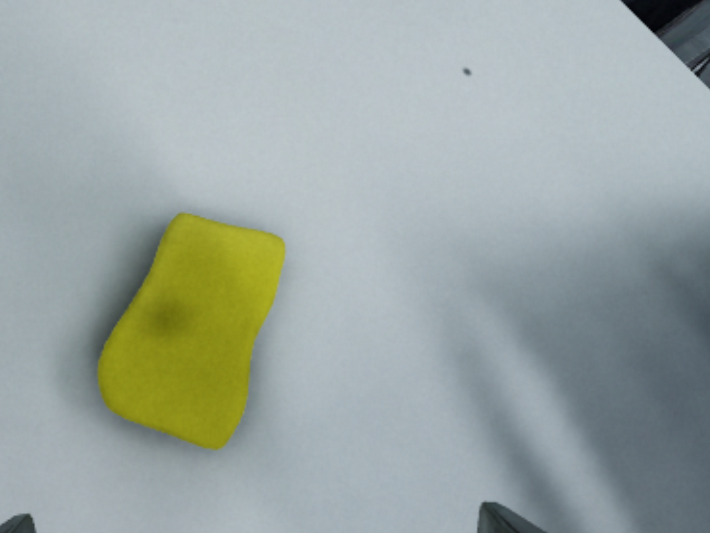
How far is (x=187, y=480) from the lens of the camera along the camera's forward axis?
0.599 feet

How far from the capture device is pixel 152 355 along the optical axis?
0.17m

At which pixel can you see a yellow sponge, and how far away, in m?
(191, 347), 0.179 m

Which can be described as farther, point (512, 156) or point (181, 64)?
point (512, 156)

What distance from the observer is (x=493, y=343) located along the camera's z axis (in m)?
0.26

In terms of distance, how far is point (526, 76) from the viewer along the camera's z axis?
1.110ft

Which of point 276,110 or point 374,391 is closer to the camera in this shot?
point 374,391

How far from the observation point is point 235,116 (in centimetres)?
23.9

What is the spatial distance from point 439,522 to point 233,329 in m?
0.13

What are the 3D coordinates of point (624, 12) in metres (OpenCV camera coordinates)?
(0.201, -0.208, 0.405)

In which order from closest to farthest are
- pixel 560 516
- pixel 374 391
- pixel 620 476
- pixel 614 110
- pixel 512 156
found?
pixel 374 391, pixel 560 516, pixel 620 476, pixel 512 156, pixel 614 110

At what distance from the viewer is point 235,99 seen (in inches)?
9.54

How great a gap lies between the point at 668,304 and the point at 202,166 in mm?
285

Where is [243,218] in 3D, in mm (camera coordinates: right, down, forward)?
(-63, -27, 224)

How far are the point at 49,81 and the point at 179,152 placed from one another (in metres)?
0.08

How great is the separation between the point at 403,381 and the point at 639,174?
23.0cm

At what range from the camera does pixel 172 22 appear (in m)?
0.24

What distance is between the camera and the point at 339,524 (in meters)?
0.20
